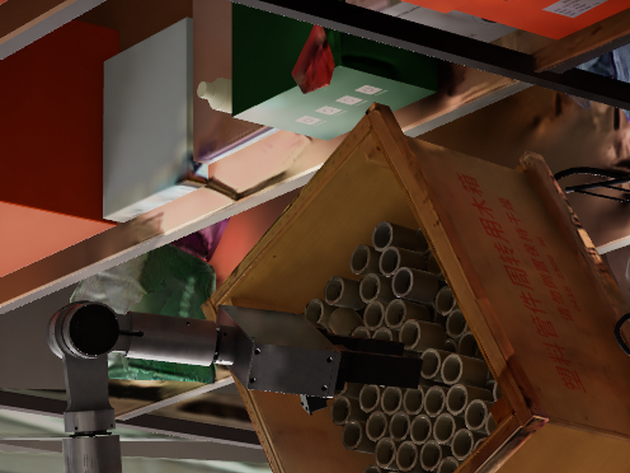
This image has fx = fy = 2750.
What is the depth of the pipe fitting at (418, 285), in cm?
287.0
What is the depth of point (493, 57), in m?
2.70
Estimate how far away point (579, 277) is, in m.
2.83
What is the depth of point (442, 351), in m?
2.80
